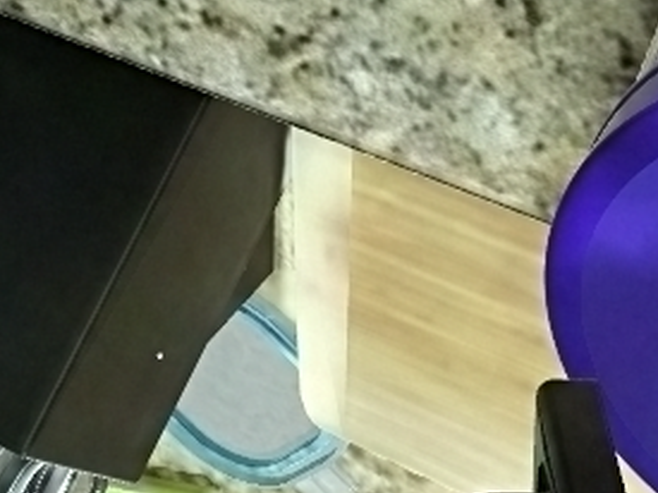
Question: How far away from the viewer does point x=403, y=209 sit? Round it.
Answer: Roughly 63 cm.

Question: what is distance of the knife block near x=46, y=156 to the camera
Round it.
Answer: Roughly 57 cm.

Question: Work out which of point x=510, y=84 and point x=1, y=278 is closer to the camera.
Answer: Point x=510, y=84.

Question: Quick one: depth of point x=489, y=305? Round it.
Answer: Roughly 64 cm.

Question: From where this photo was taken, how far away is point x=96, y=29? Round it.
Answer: Roughly 53 cm.

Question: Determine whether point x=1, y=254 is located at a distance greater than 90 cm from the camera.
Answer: Nope.

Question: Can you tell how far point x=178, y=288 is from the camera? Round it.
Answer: Roughly 60 cm.

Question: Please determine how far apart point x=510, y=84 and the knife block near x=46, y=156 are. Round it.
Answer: Roughly 23 cm.

